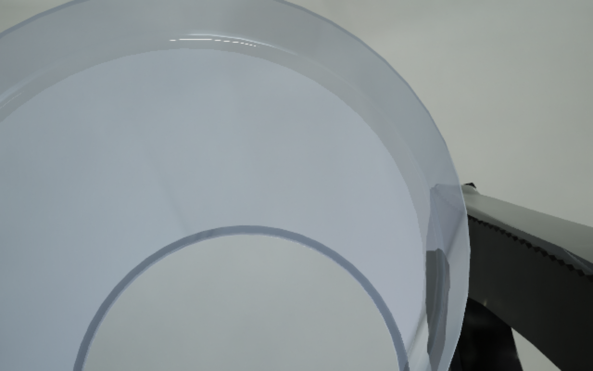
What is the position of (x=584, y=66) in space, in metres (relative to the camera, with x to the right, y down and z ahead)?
(0.083, -0.034, 0.185)

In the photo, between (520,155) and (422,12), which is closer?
(520,155)

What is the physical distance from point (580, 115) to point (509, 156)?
25 mm

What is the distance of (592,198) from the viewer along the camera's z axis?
167 mm

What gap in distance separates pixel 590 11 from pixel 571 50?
0.016m

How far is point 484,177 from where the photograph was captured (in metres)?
0.171

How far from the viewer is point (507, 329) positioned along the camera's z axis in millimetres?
68

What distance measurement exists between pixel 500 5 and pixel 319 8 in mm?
55

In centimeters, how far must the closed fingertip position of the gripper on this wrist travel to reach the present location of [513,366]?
3.9

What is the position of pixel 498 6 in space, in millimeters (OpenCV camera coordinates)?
(61, -55, 197)

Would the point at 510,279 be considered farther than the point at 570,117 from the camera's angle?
No

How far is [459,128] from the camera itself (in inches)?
7.03

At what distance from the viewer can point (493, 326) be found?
68 mm

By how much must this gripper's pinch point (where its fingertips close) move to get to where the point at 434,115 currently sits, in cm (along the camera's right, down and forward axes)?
(5.0, -2.6, 10.1)

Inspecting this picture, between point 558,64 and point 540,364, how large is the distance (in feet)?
0.284

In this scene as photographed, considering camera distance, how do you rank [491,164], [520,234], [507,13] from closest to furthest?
[520,234], [491,164], [507,13]

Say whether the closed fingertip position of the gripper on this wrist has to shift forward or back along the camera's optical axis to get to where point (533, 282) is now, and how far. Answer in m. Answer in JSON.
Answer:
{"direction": "back", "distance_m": 0.034}

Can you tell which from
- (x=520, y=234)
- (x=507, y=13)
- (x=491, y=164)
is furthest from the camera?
(x=507, y=13)

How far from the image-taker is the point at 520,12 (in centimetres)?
19.5

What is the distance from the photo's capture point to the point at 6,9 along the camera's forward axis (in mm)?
206

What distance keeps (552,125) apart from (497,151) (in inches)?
0.70

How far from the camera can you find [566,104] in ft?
0.591

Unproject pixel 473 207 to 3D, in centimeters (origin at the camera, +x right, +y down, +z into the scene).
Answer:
(1.7, 0.2, 6.2)

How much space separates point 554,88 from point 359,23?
0.060 metres

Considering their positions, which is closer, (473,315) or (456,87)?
(473,315)

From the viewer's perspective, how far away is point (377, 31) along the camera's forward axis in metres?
0.194
